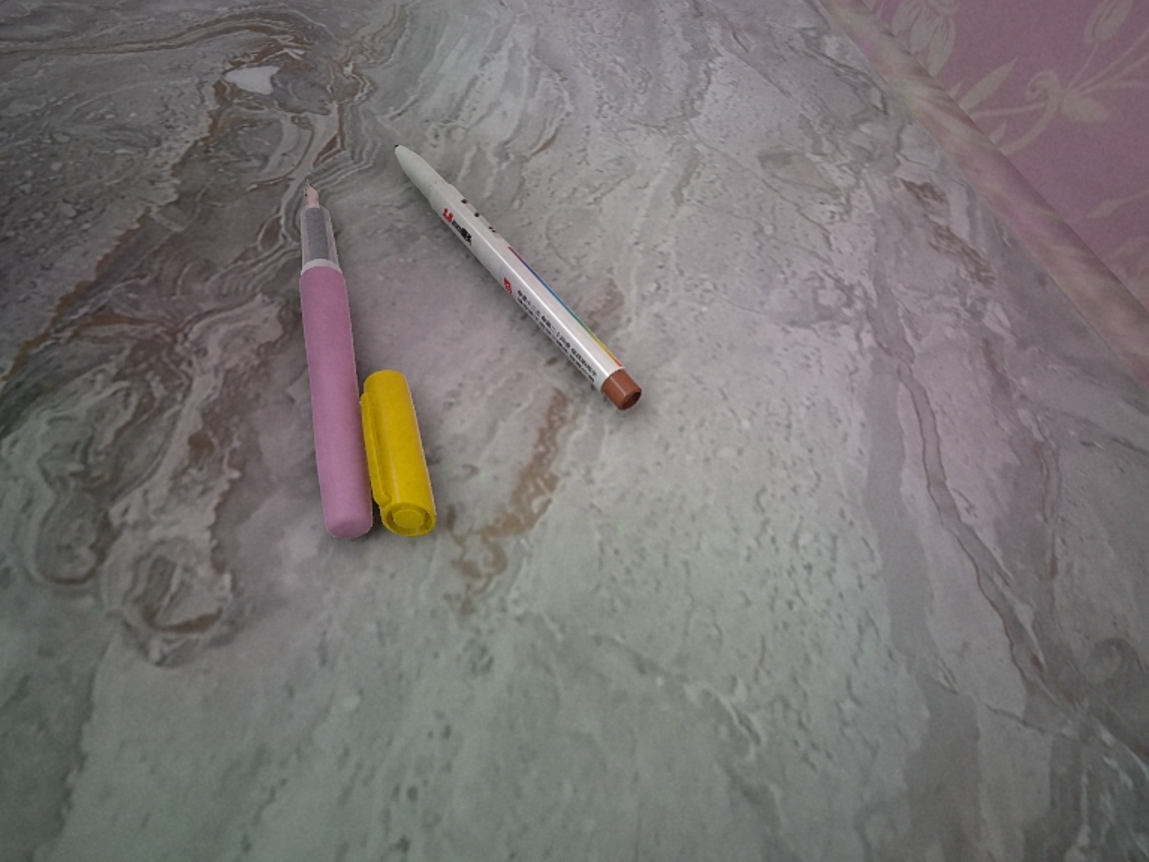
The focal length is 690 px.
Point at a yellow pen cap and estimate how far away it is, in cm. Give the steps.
Pixel: (395, 443)
Edges: (368, 459), (423, 448)
Size in pixels = √((423 - 368)² + (459 - 448)²) = 56 px
Actual size ≈ 1.3 cm
Distance = focal length × actual size / size in pixels = 690 × 1.3 / 56 = 16.0 cm
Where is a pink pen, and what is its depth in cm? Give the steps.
Pixel: (350, 487)
Edges: (308, 361), (354, 356)
Size in pixels = √((354 - 308)² + (361 - 356)²) = 46 px
Actual size ≈ 1.1 cm
Distance = focal length × actual size / size in pixels = 690 × 1.1 / 46 = 16.5 cm
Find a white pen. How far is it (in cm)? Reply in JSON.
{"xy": [539, 304], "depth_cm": 20.1}
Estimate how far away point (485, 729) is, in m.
0.136
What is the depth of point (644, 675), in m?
0.149
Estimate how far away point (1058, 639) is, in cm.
17.5
